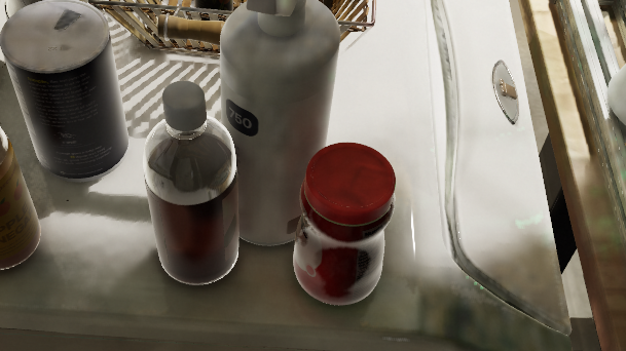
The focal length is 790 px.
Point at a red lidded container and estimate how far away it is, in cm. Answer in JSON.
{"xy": [344, 274], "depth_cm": 59.6}
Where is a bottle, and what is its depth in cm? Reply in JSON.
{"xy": [194, 185], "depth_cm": 54.1}
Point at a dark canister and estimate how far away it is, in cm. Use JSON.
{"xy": [80, 92], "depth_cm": 62.4}
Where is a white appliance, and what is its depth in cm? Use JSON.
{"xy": [516, 263], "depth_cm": 72.0}
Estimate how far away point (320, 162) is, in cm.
56.2
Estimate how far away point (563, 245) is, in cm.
108.1
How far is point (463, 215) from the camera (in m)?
0.71
